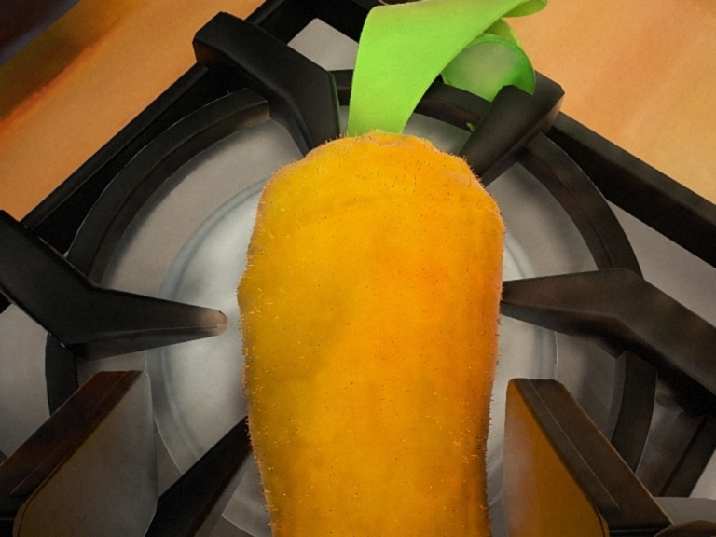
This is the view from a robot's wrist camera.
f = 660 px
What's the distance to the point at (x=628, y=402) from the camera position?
11.8 cm
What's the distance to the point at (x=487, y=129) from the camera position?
13.4 cm
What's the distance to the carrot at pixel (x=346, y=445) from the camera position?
8.2 cm
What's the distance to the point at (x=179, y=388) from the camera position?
12.8 cm
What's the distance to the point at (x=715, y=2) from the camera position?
19.1 cm
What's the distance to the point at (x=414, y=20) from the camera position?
12.0 cm
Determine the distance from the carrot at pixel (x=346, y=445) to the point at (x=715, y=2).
18.1 cm
